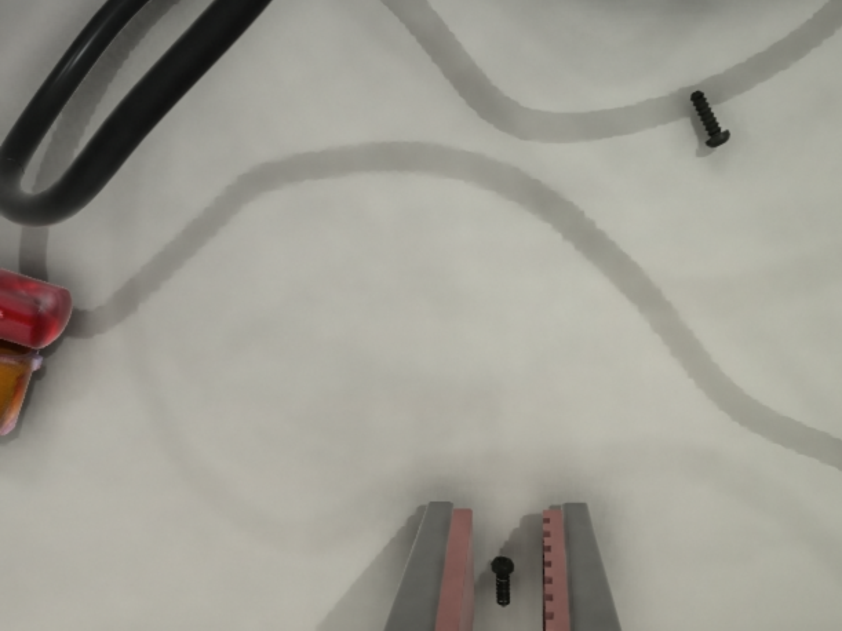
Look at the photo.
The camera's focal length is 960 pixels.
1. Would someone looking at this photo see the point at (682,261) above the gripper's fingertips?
yes
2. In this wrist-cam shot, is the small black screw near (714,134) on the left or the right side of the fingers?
right
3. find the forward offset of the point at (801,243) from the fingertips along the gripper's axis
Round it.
1 cm
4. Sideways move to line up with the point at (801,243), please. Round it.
right 5 cm
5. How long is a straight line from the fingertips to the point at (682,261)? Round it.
6 cm
